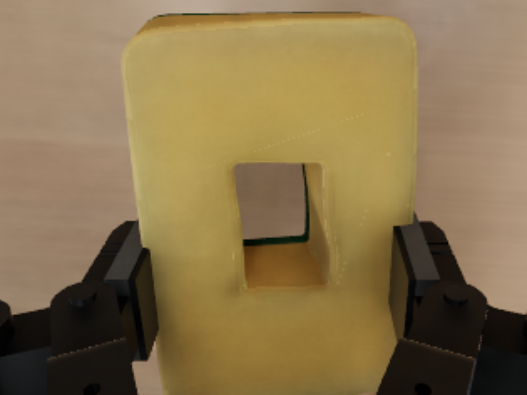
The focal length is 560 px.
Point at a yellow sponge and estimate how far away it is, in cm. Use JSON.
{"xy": [328, 345], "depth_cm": 14.5}
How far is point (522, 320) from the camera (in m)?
0.11
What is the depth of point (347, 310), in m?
0.14
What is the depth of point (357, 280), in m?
0.14
